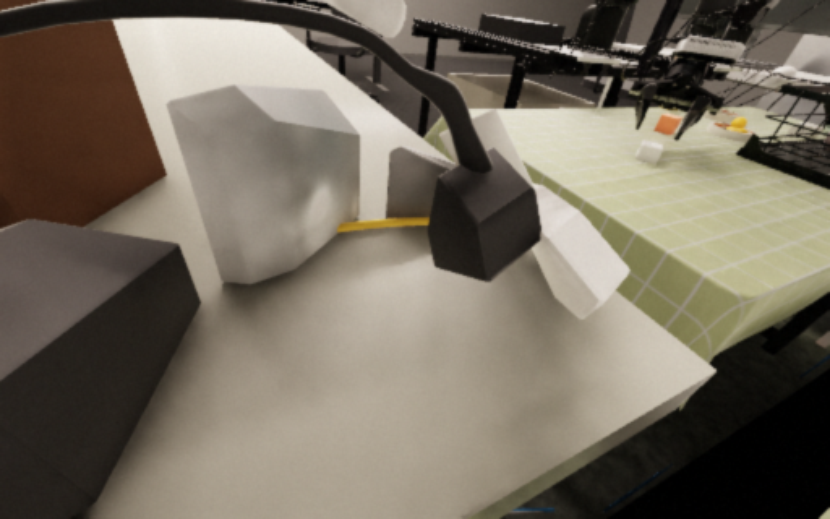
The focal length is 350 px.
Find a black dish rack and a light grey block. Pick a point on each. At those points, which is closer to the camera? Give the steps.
Black dish rack: pixel (816, 94), depth ~ 58.8 cm
Light grey block: pixel (289, 205), depth ~ 14.5 cm
Comparison: 14.5 < 58.8
Answer: light grey block
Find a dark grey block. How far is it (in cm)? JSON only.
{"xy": [521, 218], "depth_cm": 9.5}
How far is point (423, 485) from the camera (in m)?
0.099
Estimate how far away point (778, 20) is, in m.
1.454
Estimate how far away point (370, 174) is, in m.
0.257
